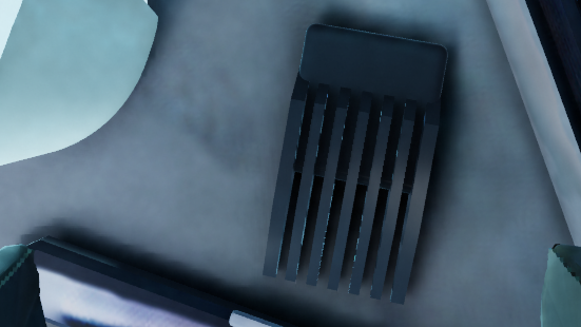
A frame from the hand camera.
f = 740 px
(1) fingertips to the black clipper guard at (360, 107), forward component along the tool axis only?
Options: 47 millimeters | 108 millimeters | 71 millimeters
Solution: 71 millimeters
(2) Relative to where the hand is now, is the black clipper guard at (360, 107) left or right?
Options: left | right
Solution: right
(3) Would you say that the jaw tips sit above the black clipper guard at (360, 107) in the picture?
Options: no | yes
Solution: no
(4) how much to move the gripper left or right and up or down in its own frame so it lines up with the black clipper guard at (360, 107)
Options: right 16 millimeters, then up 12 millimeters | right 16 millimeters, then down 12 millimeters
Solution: right 16 millimeters, then down 12 millimeters
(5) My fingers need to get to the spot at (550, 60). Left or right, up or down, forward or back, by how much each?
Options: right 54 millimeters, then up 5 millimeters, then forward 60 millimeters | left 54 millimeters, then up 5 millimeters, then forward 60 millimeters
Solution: right 54 millimeters, then up 5 millimeters, then forward 60 millimeters
